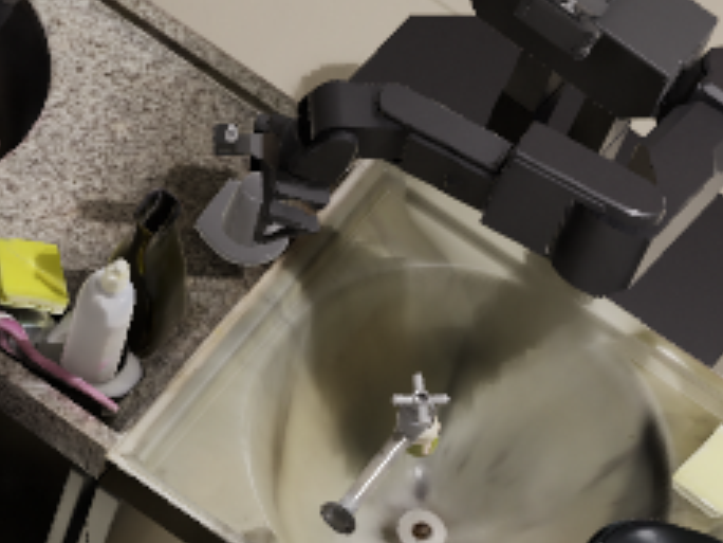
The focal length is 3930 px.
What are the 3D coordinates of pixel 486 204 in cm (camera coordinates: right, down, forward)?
(13.0, -6.9, 407.6)

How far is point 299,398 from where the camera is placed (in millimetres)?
4294

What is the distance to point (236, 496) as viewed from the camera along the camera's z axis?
13.458 feet

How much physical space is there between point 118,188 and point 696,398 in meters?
0.670

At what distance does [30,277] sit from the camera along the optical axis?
13.444 ft

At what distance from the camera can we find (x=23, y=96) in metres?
4.452

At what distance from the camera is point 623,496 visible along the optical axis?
14.099 feet

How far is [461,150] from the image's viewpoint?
4.067m

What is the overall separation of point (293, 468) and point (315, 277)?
208 mm

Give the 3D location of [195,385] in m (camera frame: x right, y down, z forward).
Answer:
(-0.175, 0.120, 4.145)

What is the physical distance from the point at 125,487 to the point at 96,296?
0.258m

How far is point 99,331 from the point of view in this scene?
13.021 feet

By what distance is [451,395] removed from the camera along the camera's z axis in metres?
4.384

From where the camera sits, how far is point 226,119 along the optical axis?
435.5cm

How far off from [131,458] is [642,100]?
734mm

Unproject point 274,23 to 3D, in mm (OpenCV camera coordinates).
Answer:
(-121, -343, 5444)
